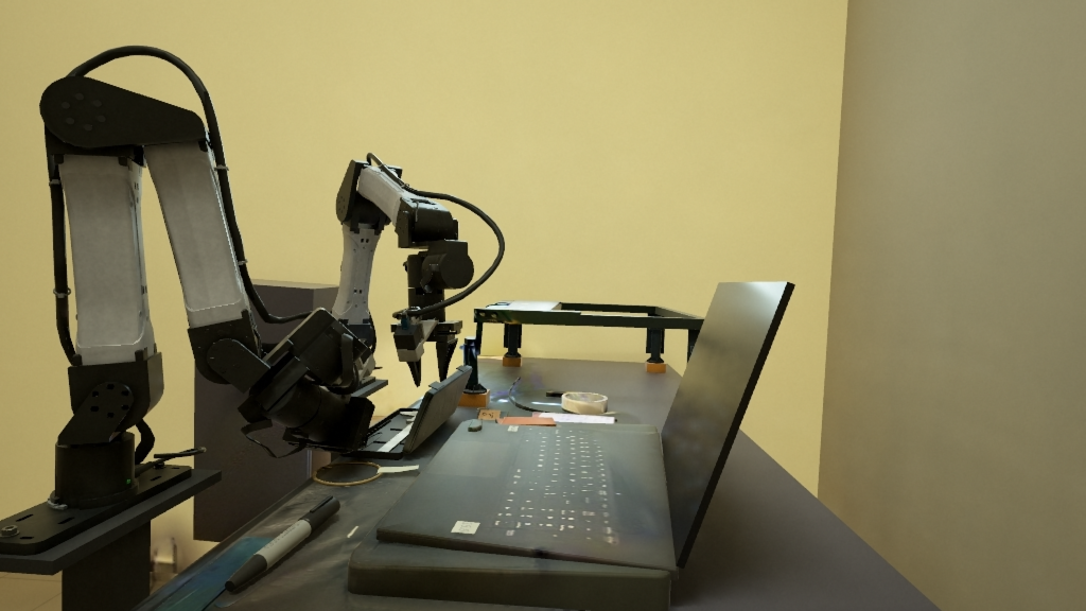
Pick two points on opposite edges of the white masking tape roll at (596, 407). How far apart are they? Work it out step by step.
Physical size ≈ 8.6 cm
Edges: (562, 403), (607, 403)
Size in pixels = 607 - 562 = 45 px
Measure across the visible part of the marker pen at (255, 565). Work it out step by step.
Physical size ≈ 9.6 cm
Edges: (225, 588), (311, 523)
Size in pixels = √((311 - 225)² + (588 - 523)²) = 108 px
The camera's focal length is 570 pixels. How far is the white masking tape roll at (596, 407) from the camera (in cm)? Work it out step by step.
Distance from the camera = focal length · physical size / size in pixels = 570 · 8.6 / 45 = 108.9 cm
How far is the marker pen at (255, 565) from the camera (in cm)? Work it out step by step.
Distance from the camera = focal length · physical size / size in pixels = 570 · 9.6 / 108 = 50.7 cm
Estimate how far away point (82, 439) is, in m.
0.532
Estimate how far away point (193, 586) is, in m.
0.444
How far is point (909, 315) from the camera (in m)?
1.332
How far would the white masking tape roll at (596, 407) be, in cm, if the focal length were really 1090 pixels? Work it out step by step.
Distance from the camera = focal length · physical size / size in pixels = 1090 · 8.6 / 45 = 208.3 cm
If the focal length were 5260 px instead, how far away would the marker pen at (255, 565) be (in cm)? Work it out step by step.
Distance from the camera = focal length · physical size / size in pixels = 5260 · 9.6 / 108 = 467.6 cm
